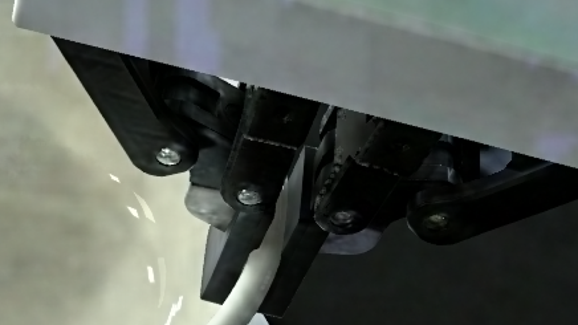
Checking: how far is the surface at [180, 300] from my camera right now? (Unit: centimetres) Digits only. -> 33.9
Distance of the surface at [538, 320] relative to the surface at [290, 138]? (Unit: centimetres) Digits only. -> 17.4
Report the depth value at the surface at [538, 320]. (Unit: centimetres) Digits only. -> 40.4
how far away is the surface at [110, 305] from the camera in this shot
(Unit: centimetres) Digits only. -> 34.5
